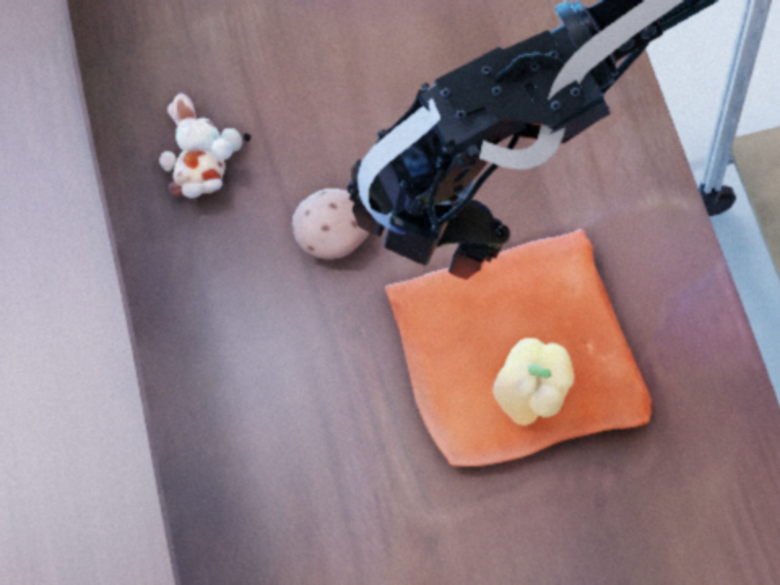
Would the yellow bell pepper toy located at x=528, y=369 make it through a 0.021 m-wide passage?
No.
